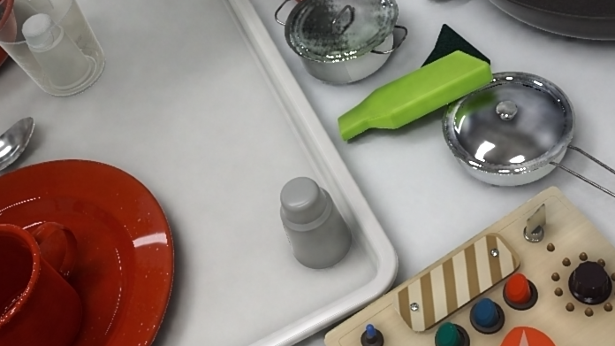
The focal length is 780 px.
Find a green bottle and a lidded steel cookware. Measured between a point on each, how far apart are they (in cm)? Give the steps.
Green bottle: at (405, 101), depth ≈ 62.6 cm
Lidded steel cookware: at (498, 130), depth ≈ 59.1 cm
Difference in the image plane ≈ 7.2 cm
Depth difference = 62.6 - 59.1 = 3.5 cm
Straight-line distance = sqrt(difference in the image plane^2 + depth difference^2) = sqrt(7.2^2 + 3.5^2) = 8.0 cm
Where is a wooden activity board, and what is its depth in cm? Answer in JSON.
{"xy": [506, 322], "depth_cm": 50.4}
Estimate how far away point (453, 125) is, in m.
0.61
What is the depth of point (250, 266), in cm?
59.9
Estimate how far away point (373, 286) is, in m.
0.54
